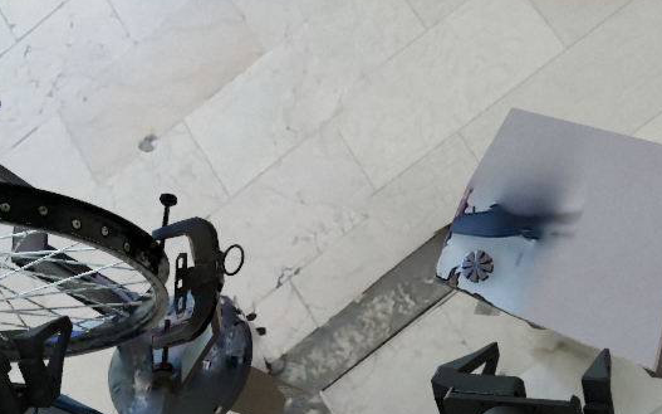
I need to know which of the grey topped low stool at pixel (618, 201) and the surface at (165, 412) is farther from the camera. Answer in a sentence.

Comparing the surface at (165, 412) and the grey topped low stool at pixel (618, 201), the more distant object is the surface at (165, 412).

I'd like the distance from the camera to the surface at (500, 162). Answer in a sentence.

The distance from the camera to the surface at (500, 162) is 1.53 meters.

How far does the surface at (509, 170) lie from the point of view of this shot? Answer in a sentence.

The depth at the surface at (509, 170) is 1.52 meters.

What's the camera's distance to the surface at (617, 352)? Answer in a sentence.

The camera sees the surface at (617, 352) at a depth of 1.40 meters.

